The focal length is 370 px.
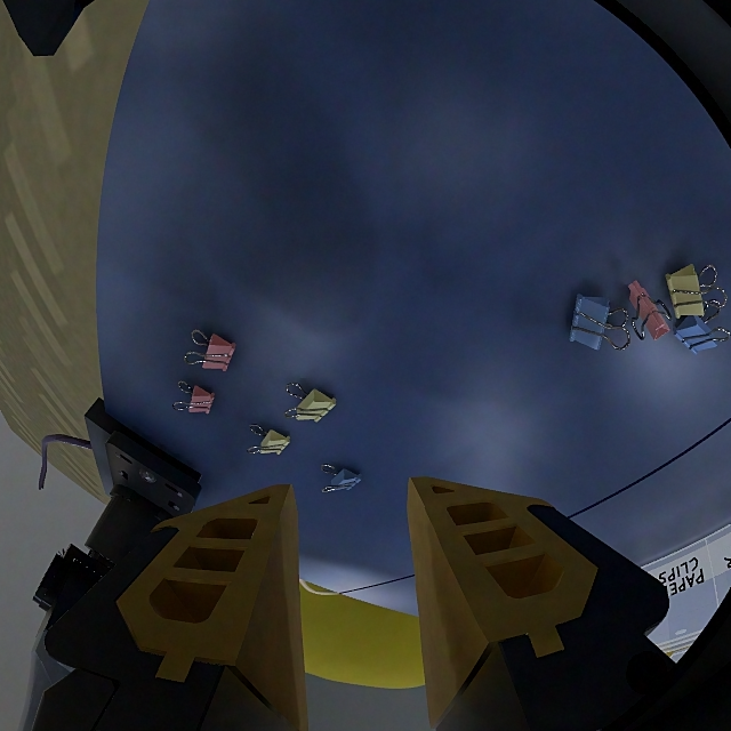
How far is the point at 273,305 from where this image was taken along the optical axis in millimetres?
117

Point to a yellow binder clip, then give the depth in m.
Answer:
[688,278], 0.071 m

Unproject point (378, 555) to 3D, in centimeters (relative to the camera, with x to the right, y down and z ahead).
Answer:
(0.9, 13.7, 24.1)

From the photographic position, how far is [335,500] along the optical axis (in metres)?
0.195

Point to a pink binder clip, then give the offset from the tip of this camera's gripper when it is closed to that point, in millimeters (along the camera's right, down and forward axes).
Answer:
[648, 305], offset (77, -49, -18)

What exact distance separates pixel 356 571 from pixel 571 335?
268mm

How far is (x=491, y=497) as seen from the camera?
7.2cm

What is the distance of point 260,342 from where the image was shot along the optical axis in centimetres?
12.9

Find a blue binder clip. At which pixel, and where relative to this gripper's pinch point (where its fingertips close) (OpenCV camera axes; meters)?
(591, 330), offset (0.068, -0.043, -0.002)

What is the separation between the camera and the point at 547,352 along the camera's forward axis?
106 millimetres

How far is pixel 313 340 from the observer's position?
123mm

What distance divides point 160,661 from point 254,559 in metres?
0.026

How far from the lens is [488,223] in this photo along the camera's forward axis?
8.5cm

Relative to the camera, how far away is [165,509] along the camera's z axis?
9.32 inches

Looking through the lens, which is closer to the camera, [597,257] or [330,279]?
[597,257]

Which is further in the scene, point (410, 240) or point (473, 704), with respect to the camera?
point (410, 240)

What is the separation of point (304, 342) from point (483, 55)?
102 mm

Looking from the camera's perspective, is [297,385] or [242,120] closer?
[242,120]

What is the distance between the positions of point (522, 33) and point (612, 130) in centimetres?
3.1

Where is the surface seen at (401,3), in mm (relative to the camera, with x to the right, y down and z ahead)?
(8, -81, 54)
